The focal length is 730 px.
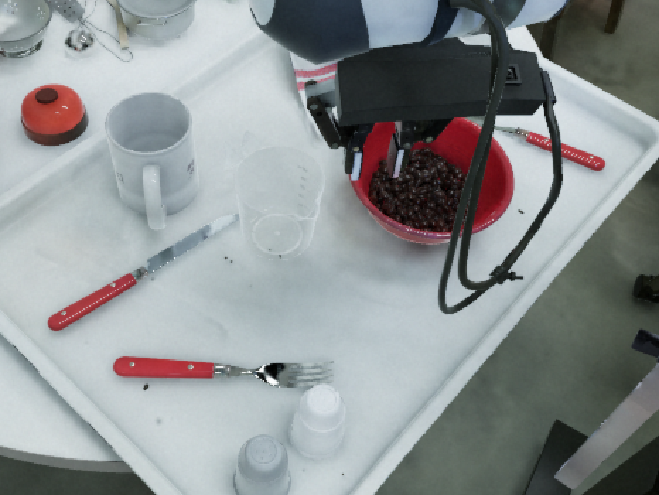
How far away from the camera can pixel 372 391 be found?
25.12 inches

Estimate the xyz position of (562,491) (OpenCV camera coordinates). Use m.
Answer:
(0.400, 0.421, 1.285)

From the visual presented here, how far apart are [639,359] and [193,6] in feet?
3.769

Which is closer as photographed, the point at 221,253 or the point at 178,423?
the point at 178,423

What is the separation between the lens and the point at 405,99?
0.463 m

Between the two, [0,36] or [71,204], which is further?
[0,36]

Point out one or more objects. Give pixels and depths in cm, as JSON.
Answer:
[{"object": "white mug", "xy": [163, 144], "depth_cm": 74.6}, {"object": "red handled fork", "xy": [270, 378], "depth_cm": 63.3}, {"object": "clear measuring jug", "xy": [279, 201], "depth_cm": 73.6}]

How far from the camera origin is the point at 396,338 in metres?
0.669

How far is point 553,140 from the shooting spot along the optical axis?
1.573 ft

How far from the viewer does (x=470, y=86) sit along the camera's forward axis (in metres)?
0.469

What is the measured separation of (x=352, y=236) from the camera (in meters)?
0.730

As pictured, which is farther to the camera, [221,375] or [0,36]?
[0,36]

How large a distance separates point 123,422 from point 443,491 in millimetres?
871

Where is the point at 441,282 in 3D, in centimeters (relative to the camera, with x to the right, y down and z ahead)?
(7.0, 2.2, 46.1)

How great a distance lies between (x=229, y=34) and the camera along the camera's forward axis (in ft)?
2.936

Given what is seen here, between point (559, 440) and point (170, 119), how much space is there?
0.968m

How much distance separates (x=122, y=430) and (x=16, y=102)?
0.418m

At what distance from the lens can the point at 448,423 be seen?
1.404m
